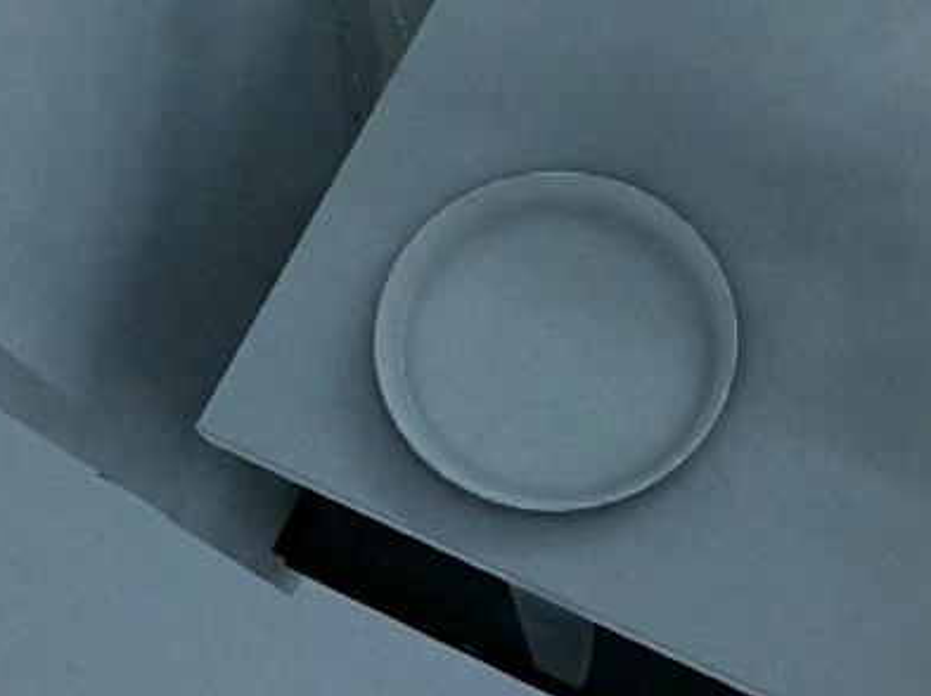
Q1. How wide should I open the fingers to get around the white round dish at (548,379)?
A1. 18.6 cm

